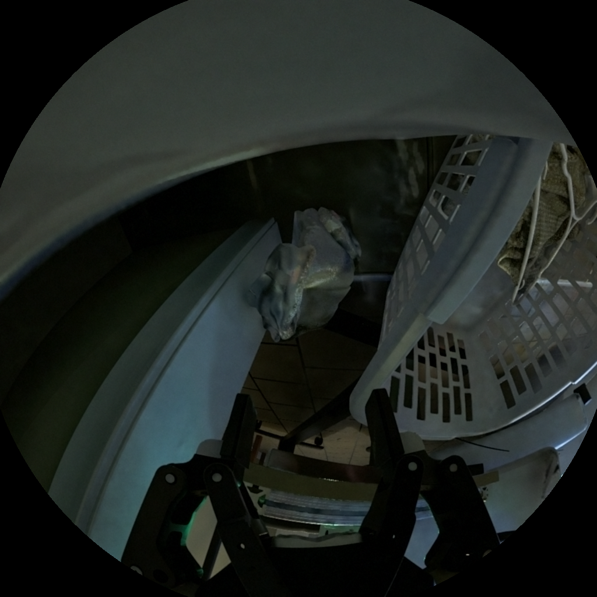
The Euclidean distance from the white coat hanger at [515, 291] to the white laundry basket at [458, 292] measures 34.7 cm.
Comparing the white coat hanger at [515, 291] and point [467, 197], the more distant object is the white coat hanger at [515, 291].
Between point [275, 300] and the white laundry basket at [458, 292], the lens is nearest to the white laundry basket at [458, 292].
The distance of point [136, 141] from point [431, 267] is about 16.1 cm.
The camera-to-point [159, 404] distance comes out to 13.5 cm.
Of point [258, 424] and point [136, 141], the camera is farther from point [258, 424].
